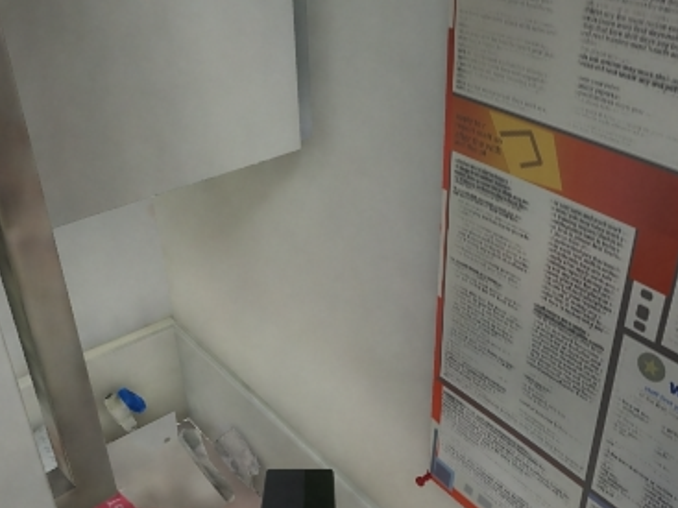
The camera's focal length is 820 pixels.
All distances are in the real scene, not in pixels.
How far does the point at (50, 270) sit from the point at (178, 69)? 32.6 cm
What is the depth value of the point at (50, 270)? 20.2 cm
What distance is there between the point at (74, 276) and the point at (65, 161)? 42.4 cm
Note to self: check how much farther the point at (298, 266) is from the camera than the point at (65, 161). 20.3 cm
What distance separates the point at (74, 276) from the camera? 87.9 cm
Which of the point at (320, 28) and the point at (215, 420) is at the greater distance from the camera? the point at (215, 420)
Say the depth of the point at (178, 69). 50.4 cm
